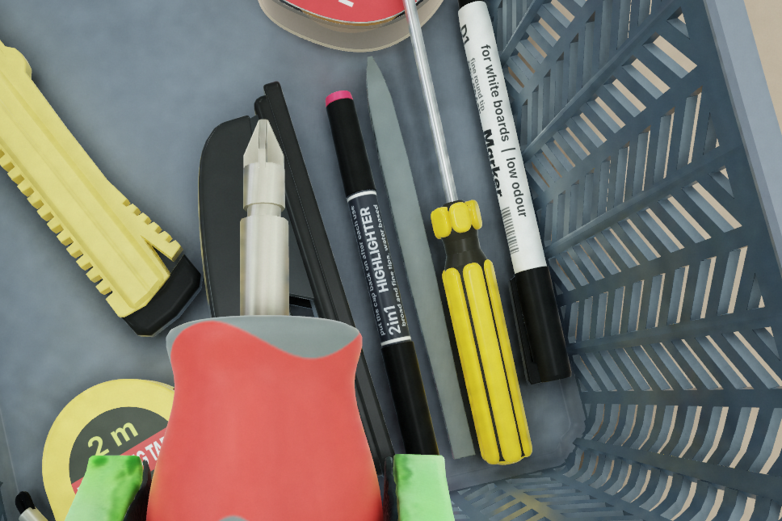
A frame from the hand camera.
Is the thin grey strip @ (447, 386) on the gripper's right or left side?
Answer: right
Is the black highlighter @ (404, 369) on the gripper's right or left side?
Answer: right
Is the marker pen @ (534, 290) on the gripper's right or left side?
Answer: right
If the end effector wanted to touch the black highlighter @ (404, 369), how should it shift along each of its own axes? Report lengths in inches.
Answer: right by 1.5, down by 1.7 and forward by 5.1
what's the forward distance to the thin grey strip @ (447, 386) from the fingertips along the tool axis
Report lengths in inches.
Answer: 5.3
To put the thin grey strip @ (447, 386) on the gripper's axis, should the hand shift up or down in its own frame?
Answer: down
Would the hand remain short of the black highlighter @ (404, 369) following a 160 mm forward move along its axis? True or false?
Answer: false
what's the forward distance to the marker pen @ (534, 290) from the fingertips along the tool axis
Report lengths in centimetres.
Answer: 14.1
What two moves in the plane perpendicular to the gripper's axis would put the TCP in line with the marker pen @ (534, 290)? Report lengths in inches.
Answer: right by 3.1 and down by 0.8
